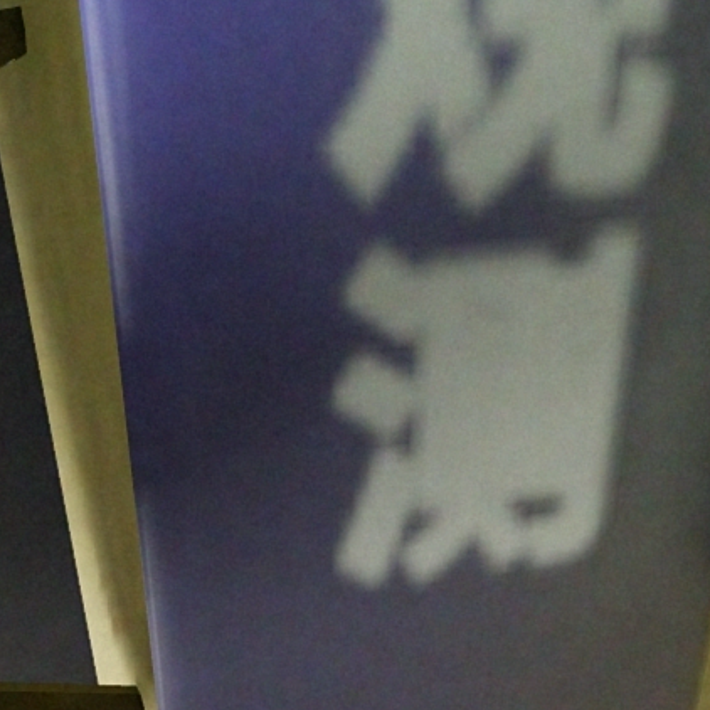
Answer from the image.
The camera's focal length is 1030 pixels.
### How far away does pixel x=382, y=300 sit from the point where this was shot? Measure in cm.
4.6 cm.

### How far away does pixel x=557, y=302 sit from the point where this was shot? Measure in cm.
4.8 cm.

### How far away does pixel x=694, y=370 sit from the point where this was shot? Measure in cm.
5.2 cm.

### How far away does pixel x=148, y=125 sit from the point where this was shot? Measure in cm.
4.1 cm.

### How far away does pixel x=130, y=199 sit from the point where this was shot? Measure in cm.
4.2 cm.

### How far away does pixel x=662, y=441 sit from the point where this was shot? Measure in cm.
5.3 cm.

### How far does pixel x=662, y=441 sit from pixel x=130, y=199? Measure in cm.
2.9 cm.

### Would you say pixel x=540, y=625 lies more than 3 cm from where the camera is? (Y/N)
Y.

